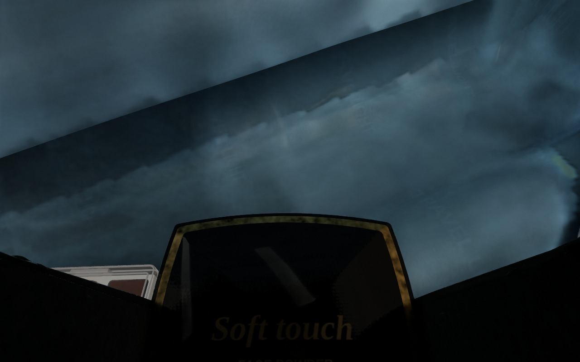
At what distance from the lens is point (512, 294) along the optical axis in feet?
0.19

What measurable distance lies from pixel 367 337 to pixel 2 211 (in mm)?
184

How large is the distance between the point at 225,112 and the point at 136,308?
0.13 m

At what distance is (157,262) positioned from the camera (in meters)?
0.18

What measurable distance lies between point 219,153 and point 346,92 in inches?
3.17

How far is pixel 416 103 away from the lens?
0.21m

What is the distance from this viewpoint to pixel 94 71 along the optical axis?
0.396 feet

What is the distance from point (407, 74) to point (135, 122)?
15.7 cm

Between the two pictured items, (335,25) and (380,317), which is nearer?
(380,317)

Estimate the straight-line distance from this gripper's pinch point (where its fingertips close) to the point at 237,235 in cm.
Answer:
2.2

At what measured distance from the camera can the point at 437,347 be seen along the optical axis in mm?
84

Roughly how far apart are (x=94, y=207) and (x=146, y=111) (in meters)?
0.06

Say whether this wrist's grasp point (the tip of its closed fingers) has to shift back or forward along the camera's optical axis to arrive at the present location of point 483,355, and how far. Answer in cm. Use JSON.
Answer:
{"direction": "back", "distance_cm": 3.4}

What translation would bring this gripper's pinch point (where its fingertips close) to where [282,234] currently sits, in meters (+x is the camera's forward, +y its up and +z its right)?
(0.002, 0.018, 0.000)

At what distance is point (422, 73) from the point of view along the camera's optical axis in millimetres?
217

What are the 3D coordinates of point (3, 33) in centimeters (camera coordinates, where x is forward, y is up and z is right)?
(11.2, 4.6, -8.9)

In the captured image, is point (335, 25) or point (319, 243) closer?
point (319, 243)

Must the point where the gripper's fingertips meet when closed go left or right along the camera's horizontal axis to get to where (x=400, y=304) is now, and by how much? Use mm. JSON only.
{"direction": "right", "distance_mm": 30}

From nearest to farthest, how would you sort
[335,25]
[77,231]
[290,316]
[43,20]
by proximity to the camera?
[290,316]
[43,20]
[335,25]
[77,231]

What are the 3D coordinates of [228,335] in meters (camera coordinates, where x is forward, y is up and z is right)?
(0.087, -0.037, -0.015)

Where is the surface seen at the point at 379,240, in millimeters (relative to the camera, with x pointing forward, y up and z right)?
(102, -17, 25)

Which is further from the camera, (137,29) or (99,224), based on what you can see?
(99,224)

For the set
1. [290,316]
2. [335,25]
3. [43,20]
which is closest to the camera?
[290,316]

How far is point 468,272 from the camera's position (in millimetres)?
151

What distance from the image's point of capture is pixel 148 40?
122mm

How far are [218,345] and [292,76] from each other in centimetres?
14.8

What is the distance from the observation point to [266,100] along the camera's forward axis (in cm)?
19.8
